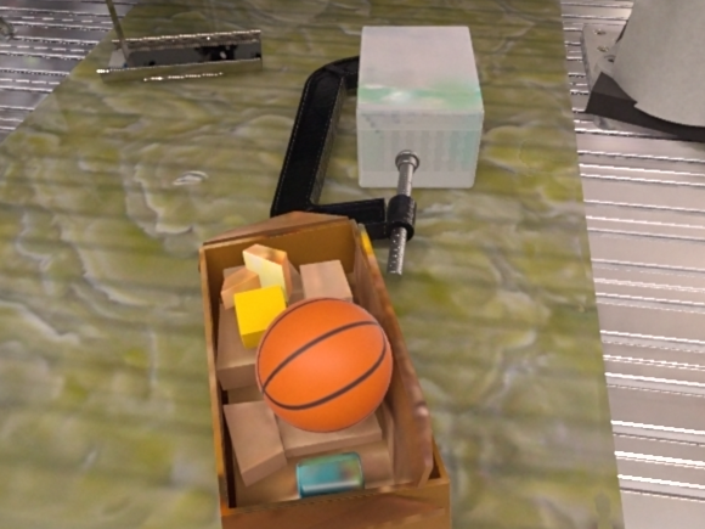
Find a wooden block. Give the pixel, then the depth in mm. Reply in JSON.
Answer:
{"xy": [248, 427], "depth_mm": 278}

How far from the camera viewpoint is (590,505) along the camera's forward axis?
36.2 centimetres

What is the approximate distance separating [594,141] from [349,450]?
48.3 cm

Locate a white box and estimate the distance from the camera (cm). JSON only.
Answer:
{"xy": [400, 73], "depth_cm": 56.1}

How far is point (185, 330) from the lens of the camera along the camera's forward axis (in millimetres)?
470

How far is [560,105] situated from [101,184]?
49.9cm

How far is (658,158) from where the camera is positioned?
610 mm

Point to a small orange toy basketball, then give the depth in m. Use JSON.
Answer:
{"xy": [326, 355], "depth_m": 0.242}

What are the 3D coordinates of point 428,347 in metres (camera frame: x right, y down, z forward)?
(0.058, 0.063, 0.451)

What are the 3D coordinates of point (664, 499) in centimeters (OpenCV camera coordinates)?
(19.7, 14.9, 36.3)

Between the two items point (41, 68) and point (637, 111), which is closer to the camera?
point (637, 111)

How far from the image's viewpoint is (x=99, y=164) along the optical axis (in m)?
0.623

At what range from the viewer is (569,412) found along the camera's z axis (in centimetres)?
40.8

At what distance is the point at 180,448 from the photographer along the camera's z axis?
40.0 cm

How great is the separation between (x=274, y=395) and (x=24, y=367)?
0.291 m

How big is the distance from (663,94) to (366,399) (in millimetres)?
498

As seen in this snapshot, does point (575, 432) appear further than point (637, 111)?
No

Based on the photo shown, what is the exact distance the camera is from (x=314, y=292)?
0.992ft

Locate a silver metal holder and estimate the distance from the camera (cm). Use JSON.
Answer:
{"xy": [221, 58], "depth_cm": 76.4}

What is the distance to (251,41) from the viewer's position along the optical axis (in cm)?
79.3

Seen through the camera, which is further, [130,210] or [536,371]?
[130,210]
